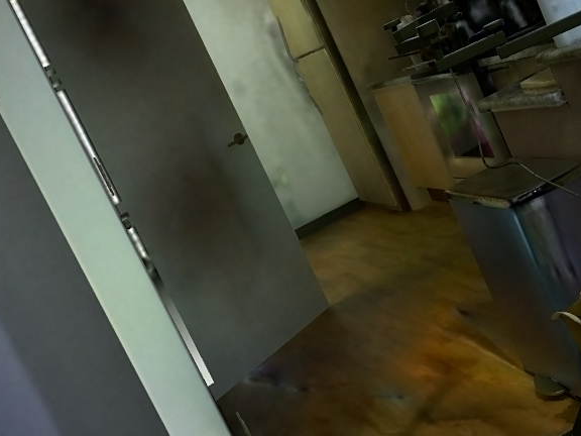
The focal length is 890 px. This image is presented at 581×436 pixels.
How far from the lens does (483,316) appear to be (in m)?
3.523

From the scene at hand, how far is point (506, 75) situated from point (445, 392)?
155.0cm

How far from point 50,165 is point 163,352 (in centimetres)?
53.4

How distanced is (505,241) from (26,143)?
4.340 ft

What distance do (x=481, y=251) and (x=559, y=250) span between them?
1.237 ft

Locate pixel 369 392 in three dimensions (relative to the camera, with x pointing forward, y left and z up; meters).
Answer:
(3.323, -0.295, -0.649)

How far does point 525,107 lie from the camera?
8.339 feet

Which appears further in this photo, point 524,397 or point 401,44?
point 524,397

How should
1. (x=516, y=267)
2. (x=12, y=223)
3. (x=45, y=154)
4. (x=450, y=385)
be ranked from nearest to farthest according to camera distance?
(x=45, y=154) → (x=516, y=267) → (x=12, y=223) → (x=450, y=385)

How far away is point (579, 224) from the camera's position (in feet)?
7.806

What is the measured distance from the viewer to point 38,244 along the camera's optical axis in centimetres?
271.7

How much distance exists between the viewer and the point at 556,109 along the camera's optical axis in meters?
2.448

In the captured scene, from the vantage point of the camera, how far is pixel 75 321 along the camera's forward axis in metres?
2.759

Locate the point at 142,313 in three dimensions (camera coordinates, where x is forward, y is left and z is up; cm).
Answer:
(217.3, 36.3, -23.4)

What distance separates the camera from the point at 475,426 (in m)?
2.719

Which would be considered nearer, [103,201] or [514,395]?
[103,201]

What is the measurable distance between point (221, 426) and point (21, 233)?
3.048ft

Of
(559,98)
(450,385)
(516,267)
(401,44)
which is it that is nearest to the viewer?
(401,44)

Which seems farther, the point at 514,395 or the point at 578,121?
the point at 514,395

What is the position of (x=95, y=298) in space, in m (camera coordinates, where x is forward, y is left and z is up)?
(2.768, 0.611, -0.251)

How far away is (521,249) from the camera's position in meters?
2.441

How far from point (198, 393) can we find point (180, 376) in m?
0.063

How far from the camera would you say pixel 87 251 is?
2.132 meters
